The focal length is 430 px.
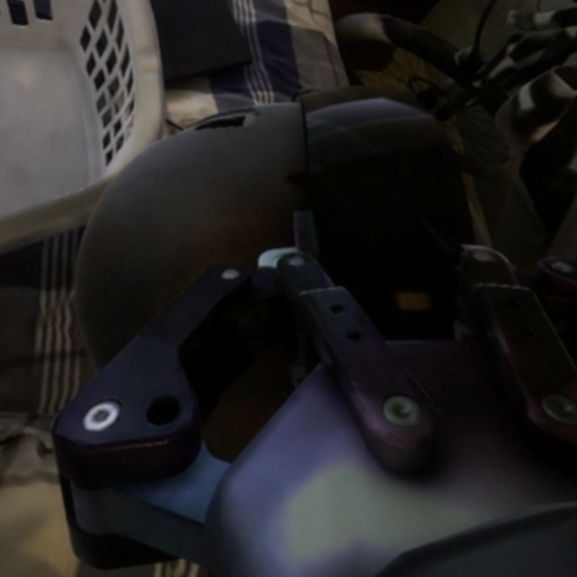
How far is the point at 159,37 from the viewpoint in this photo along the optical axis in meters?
0.610

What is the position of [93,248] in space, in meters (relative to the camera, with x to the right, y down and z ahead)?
(-0.100, -0.028, 0.222)

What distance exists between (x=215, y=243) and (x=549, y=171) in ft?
2.691

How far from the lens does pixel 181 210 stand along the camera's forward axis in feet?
0.613

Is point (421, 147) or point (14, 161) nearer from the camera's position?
point (421, 147)

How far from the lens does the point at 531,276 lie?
127mm

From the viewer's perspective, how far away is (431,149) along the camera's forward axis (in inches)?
6.35

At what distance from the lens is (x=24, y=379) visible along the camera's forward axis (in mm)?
524

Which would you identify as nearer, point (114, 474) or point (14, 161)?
point (114, 474)

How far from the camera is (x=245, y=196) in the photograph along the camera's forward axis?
0.178 m

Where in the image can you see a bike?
(542, 145)

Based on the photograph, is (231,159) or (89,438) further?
(231,159)

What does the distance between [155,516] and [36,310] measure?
20.43 inches

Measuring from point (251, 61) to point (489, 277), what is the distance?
0.680 metres

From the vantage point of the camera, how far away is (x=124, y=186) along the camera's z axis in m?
0.219

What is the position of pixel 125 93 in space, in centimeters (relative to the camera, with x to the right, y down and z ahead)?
(-18.9, -23.2, 44.4)

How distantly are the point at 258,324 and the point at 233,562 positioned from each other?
63 millimetres

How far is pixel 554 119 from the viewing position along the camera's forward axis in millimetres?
426
